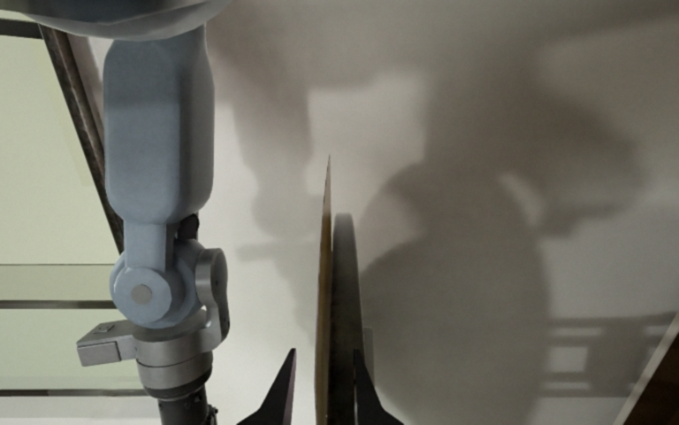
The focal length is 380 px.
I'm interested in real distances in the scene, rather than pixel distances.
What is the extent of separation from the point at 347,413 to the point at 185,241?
28.6cm

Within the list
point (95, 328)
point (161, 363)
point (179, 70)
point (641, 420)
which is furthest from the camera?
point (641, 420)

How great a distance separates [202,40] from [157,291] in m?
0.23

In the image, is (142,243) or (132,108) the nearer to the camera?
(132,108)

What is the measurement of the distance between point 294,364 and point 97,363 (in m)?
0.36

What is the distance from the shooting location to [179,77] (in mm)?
319

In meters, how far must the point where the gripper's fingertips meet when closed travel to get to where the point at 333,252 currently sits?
0.12

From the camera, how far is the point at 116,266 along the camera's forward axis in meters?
0.36

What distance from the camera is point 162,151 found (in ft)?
1.07

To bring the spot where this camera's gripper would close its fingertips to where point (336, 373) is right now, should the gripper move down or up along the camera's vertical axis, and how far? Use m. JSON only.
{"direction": "down", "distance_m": 0.020}

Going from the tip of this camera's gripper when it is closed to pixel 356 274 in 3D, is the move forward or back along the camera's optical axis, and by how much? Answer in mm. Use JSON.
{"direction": "forward", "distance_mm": 89}

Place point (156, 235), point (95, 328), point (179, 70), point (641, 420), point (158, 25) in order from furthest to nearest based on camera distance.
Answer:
1. point (641, 420)
2. point (95, 328)
3. point (156, 235)
4. point (179, 70)
5. point (158, 25)

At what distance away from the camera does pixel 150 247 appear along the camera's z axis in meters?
0.34

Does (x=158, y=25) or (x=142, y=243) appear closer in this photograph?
(x=158, y=25)

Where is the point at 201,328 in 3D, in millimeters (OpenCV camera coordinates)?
(-141, 118, 389)

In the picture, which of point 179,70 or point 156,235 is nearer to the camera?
point 179,70

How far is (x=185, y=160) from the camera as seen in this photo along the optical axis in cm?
33.5

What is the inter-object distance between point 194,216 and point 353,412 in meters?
0.28

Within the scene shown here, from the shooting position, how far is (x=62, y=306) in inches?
30.80

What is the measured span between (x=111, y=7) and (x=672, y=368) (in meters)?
1.07

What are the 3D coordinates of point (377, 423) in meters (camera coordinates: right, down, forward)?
(0.010, 0.056, 0.102)

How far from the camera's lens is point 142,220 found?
336 millimetres

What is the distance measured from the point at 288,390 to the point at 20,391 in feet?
3.82

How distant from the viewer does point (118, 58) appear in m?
0.31

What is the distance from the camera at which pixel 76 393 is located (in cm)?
92.2

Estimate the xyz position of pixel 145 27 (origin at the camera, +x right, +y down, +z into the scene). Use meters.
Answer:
(-0.078, -0.074, 0.154)

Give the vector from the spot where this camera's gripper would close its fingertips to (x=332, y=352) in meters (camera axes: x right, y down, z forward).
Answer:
(0.002, 0.015, 0.037)
